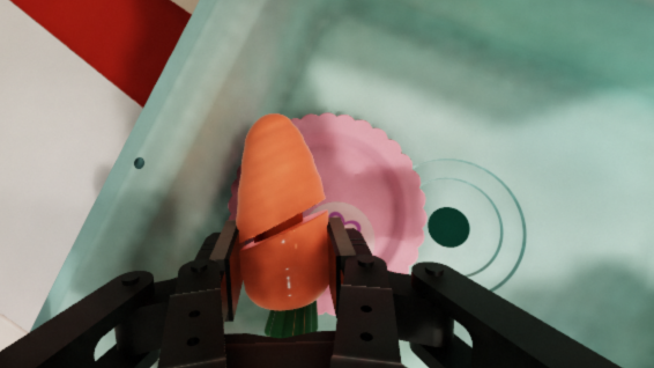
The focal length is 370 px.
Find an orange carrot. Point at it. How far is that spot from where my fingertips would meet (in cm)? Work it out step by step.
Where the fingertips would meet: pixel (284, 247), depth ≈ 15.1 cm
Orange carrot: pixel (276, 164), depth ≈ 13.8 cm
Ahead = object depth - fingertip depth = 13.8 - 15.1 = -1.3 cm
Right of the fingertips ≈ -0.3 cm
Down from the fingertips ≈ -3.4 cm
Straight-line distance = √(ahead² + right² + down²) = √((-1.3)² + (-0.3)² + (-3.4)²) = 3.7 cm
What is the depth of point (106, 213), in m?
0.135
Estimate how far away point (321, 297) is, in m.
0.168
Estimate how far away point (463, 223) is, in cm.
19.6
